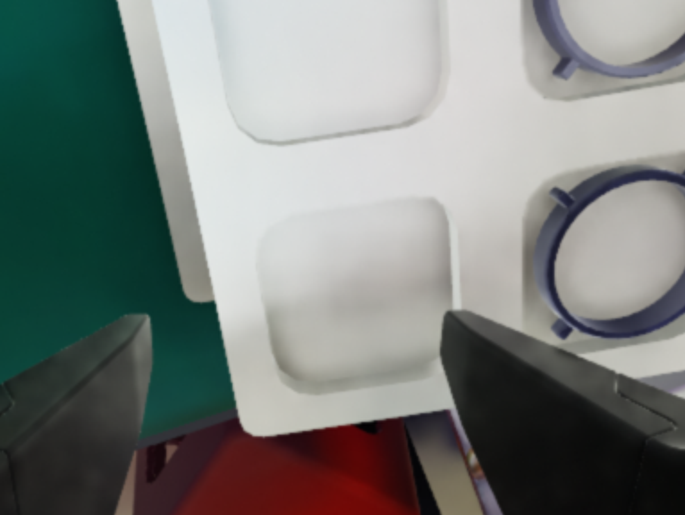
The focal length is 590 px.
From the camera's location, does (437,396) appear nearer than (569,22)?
No

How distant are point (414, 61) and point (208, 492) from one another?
2.024 feet

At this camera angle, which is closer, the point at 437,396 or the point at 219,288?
the point at 219,288

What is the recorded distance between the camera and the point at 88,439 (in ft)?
0.249

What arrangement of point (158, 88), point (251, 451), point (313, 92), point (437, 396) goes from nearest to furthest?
point (313, 92) → point (437, 396) → point (158, 88) → point (251, 451)

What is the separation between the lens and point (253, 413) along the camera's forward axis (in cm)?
16.0

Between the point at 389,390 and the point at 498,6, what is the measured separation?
99 mm

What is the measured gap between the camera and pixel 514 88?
13.8 cm

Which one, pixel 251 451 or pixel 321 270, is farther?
pixel 251 451

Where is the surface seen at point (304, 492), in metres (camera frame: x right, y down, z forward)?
(-0.045, 0.261, 0.667)

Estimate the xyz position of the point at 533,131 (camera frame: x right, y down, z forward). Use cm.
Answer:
(4.4, -3.0, 14.2)

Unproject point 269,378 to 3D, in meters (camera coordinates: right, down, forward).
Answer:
(-0.020, 0.032, 0.156)

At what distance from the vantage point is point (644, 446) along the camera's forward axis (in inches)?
2.59

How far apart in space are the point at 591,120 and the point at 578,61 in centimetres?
1.5

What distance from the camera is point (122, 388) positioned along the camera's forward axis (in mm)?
88

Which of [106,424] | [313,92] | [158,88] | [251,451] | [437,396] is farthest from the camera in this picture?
[251,451]

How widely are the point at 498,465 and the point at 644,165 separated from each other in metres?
0.096

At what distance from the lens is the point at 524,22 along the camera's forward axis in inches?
5.45

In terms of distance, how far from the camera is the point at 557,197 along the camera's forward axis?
150 millimetres

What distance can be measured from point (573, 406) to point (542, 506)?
17 millimetres

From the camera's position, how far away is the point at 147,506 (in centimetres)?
73.2

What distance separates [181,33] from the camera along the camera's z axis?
0.397 feet

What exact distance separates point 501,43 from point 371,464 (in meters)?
0.661
